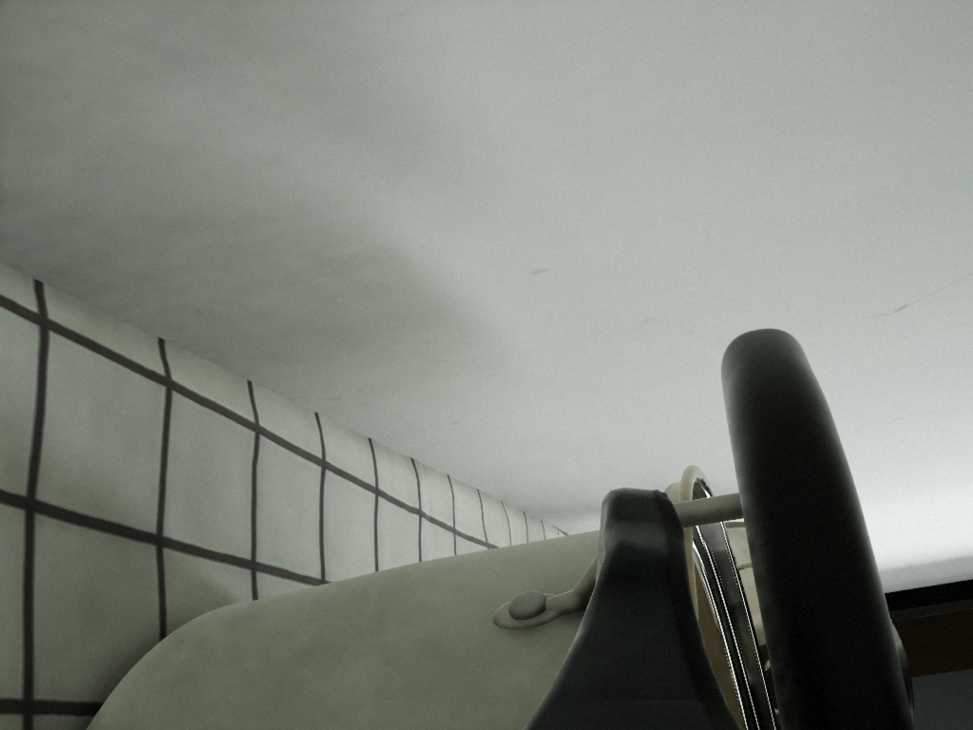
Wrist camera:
Sideways, where's the spot at pixel (335, 39) compared to the fingertips (cm)?
left by 6.7 centimeters
What lateral correction lines the TCP up with the spot at pixel (289, 187) (cm)?
left by 8.2 centimeters
Where is the spot at pixel (704, 23) left-right relative to the gripper fingers, and how far (cm)?
left by 0.8 centimeters
What's the forward offset of the spot at pixel (289, 187) from the fingertips along the tool axis (cm)?
~10.7 centimeters
What's the forward offset of the spot at pixel (335, 39) from the fingertips along the tool axis (cm)?
~7.4 centimeters
Camera-to-spot at pixel (704, 23) range (cm)?
~17.8 centimeters
